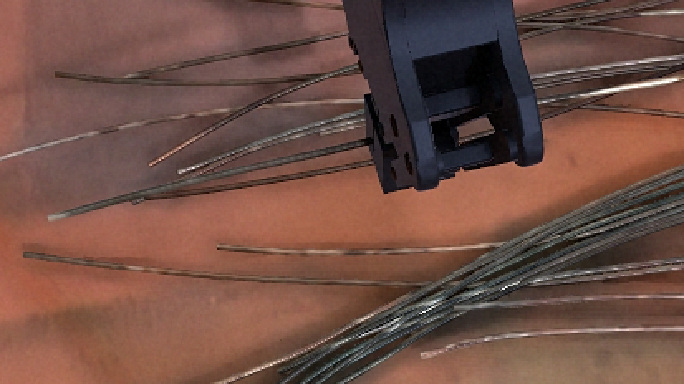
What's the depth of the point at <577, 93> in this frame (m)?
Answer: roughly 0.28 m
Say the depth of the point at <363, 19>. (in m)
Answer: roughly 0.22 m
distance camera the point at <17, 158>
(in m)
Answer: roughly 0.34 m
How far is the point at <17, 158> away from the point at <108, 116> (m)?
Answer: roughly 0.03 m
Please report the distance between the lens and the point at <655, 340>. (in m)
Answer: roughly 0.32 m
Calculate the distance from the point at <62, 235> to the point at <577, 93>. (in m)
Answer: roughly 0.15 m
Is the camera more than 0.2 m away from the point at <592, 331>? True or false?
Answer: true
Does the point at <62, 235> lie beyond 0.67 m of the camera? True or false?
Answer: false
